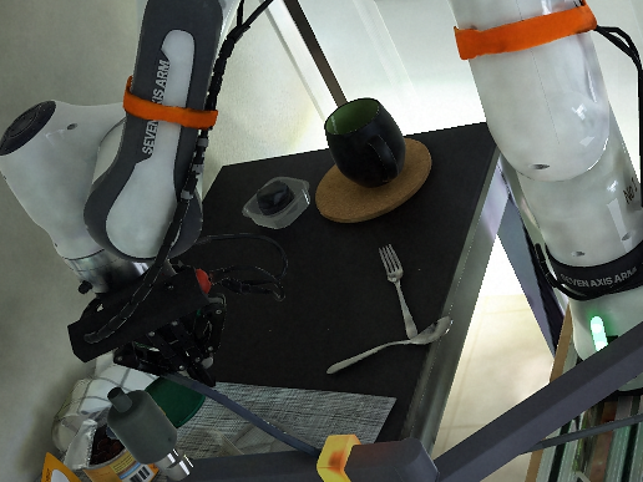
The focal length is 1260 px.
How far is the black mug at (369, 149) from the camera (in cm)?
186.9
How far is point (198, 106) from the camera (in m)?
1.04
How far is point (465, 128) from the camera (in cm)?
187.7
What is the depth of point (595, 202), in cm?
119.5
